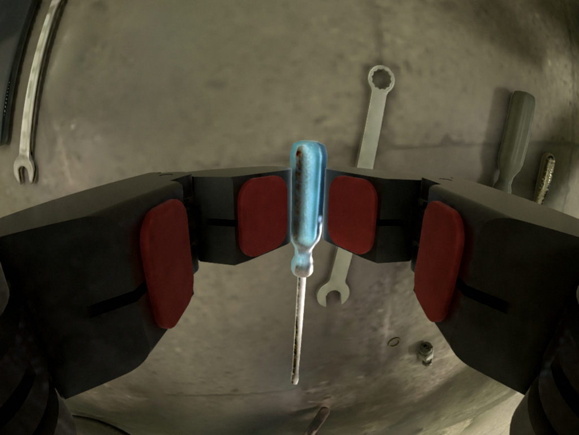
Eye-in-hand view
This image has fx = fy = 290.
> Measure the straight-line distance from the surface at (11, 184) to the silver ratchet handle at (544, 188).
58.7 cm
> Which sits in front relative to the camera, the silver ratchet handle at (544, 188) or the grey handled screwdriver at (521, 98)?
the grey handled screwdriver
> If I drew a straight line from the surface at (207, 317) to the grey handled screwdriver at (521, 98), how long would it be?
38.1 cm
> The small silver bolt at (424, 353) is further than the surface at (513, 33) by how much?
11.9 cm
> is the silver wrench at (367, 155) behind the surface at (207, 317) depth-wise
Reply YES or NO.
NO
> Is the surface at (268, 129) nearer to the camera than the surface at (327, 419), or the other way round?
the surface at (268, 129)
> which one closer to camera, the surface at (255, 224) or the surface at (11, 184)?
the surface at (255, 224)
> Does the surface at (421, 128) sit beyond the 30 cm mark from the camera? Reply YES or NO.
NO
